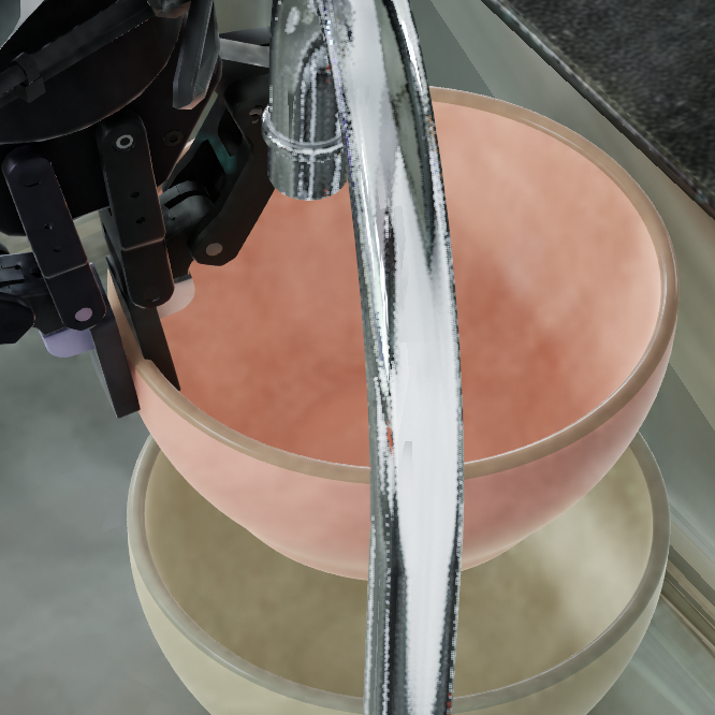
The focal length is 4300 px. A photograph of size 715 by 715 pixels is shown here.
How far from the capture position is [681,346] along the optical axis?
123.8 cm

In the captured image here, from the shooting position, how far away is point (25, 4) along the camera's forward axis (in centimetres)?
96.6

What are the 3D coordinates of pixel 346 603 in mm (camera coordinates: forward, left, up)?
(1274, 3, -73)

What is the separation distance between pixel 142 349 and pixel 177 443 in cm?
2.6

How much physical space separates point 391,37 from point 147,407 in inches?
13.96

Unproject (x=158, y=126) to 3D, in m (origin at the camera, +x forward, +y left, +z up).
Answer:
(1.065, 0.049, 0.057)

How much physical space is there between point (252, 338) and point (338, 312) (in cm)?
2.8

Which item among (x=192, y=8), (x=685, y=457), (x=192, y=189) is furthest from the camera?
(x=685, y=457)

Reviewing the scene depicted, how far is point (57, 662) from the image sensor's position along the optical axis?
1264 mm

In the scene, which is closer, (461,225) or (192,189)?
(192,189)

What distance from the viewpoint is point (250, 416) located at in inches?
47.25

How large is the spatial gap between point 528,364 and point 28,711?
0.594 feet

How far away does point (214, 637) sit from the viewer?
1.24m

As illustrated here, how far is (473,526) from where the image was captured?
1.11 metres

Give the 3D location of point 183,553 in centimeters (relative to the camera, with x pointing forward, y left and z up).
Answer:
(124.1, 5.0, -5.7)

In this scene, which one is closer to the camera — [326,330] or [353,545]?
[353,545]

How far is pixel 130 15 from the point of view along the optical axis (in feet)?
3.24

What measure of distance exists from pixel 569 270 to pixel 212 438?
14.3 cm

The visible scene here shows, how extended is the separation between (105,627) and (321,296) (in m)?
0.13

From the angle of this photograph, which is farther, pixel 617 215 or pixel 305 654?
pixel 305 654

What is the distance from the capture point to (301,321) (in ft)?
3.99

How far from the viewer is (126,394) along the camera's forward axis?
3.696 feet

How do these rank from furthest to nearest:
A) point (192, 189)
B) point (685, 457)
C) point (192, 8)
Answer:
point (685, 457) → point (192, 189) → point (192, 8)
